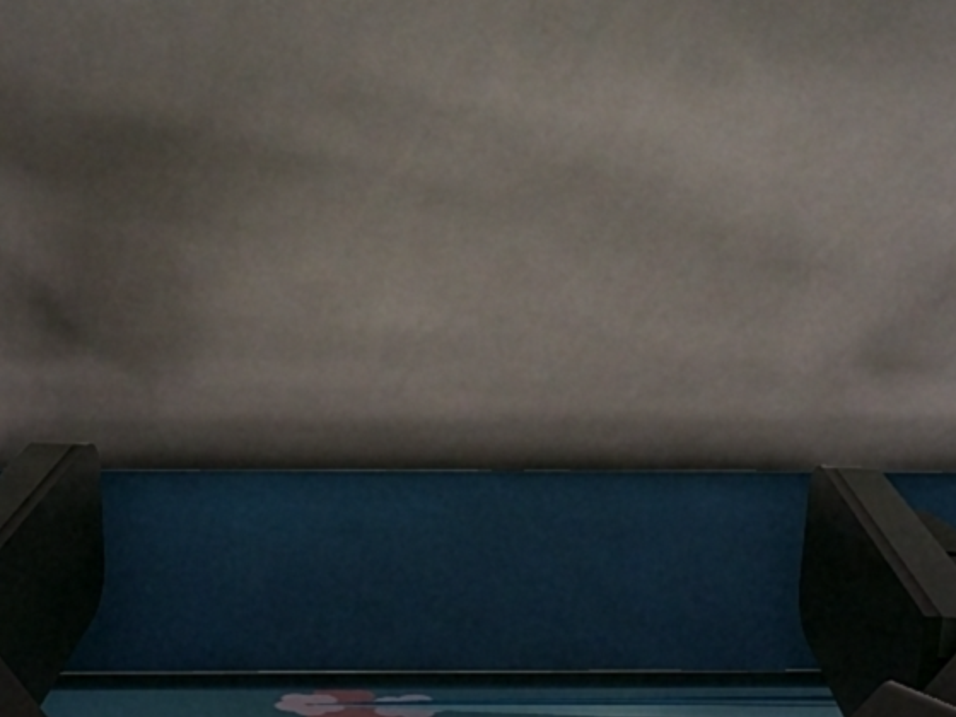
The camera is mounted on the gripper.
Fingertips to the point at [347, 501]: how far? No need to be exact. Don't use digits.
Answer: one inch
